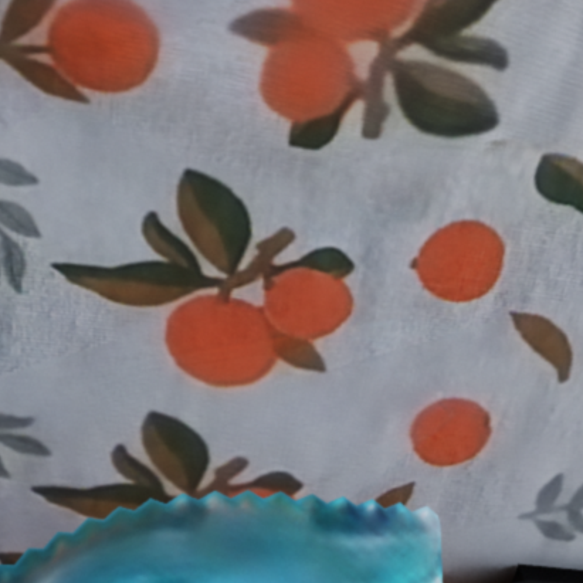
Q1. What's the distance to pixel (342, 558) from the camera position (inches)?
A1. 3.1

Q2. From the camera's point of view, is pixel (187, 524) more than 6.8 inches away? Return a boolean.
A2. False

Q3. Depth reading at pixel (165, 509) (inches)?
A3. 3.0

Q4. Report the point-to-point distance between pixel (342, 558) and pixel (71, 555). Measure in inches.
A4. 0.8

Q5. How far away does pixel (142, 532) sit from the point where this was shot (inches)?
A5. 3.0

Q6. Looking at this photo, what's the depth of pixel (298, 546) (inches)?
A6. 3.1

